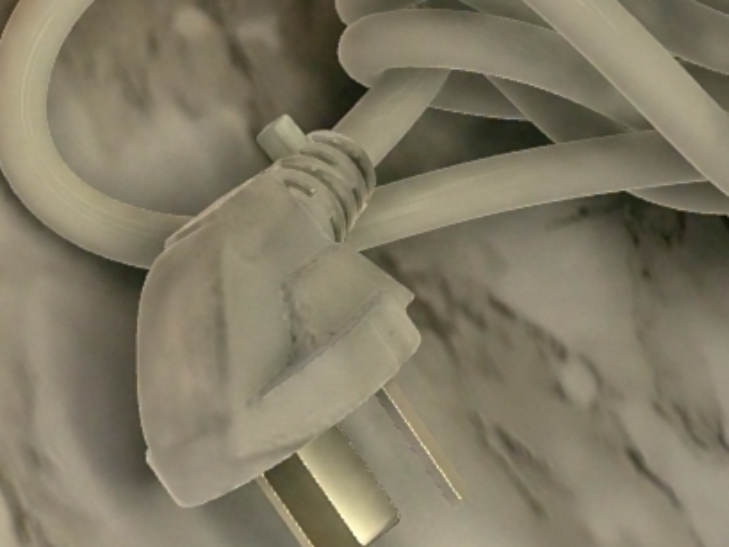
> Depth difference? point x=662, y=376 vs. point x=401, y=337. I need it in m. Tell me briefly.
Roughly 0.049 m farther from the camera.
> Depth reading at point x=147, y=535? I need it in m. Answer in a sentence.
Point x=147, y=535 sits about 0.271 m away.
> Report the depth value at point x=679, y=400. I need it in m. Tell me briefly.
About 0.303 m.
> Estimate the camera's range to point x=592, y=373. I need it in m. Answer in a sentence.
It's 0.300 m away.
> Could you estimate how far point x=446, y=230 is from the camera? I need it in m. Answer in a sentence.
It's roughly 0.299 m from the lens.
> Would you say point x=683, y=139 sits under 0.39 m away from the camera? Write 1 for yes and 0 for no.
1
